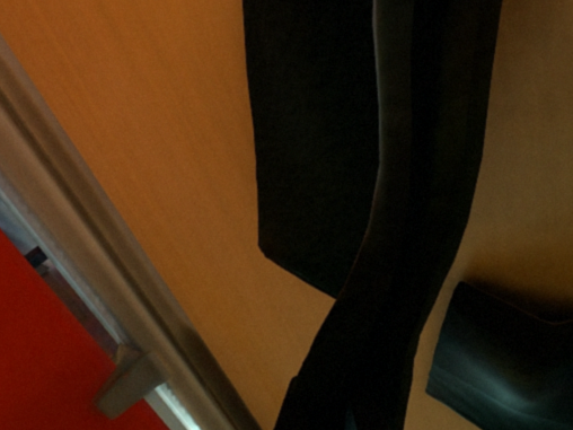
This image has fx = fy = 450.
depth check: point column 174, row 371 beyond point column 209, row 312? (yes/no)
yes
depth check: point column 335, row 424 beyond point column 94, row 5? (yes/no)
no
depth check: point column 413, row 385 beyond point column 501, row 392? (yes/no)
yes
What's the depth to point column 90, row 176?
about 440 mm
